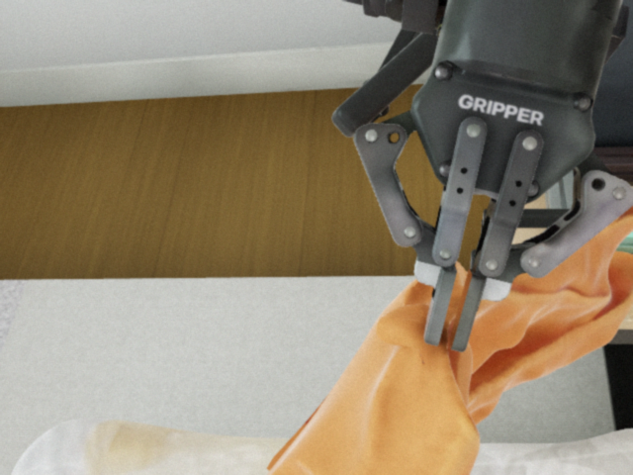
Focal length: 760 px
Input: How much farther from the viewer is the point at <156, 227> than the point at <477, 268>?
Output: 1.85 m
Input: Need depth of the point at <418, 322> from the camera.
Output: 0.37 m
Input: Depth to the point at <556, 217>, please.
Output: 1.07 m
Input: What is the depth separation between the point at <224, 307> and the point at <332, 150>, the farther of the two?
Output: 0.32 m
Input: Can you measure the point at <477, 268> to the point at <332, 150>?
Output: 1.97 m
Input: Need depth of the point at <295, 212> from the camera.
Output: 2.17 m
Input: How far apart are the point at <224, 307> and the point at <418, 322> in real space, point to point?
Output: 1.65 m
